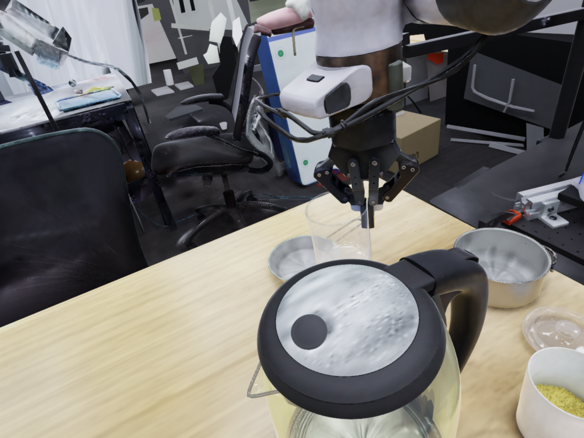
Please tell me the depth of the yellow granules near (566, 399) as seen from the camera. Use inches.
14.6
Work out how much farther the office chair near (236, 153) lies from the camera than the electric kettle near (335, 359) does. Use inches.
60.5
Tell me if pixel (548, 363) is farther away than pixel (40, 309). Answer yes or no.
No
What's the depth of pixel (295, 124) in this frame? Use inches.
89.6
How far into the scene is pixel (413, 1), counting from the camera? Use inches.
13.5
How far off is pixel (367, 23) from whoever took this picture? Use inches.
13.1
